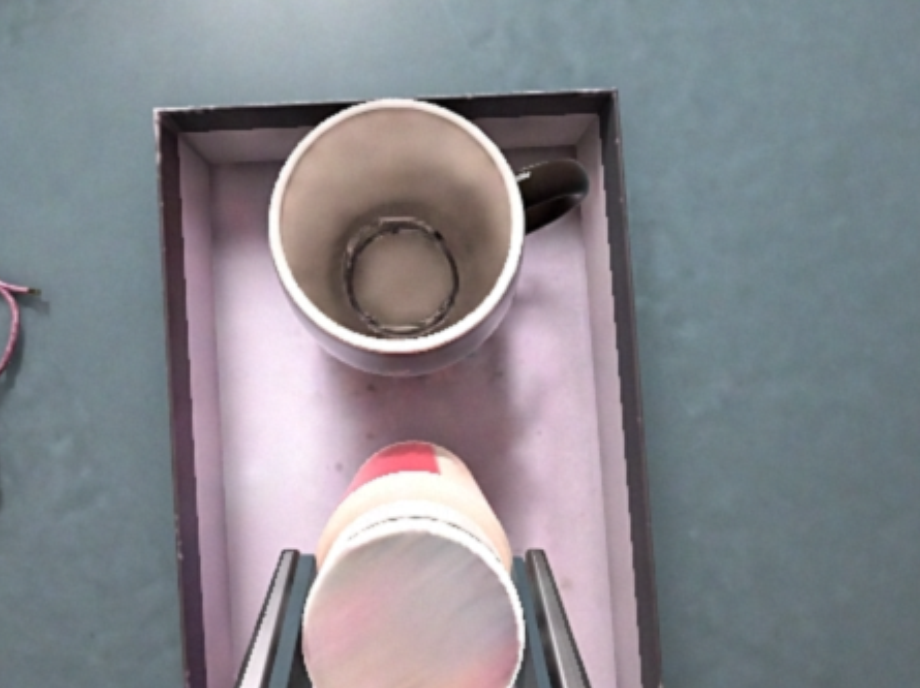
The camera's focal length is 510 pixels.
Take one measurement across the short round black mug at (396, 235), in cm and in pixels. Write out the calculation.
Real size ≈ 7.6 cm
Edges: (320, 346), (473, 125)
Apparent size = √((473 − 320)² + (346 − 125)²) = 269 px
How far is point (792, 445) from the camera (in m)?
0.221
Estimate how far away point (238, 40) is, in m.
0.223
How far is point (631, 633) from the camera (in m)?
0.197
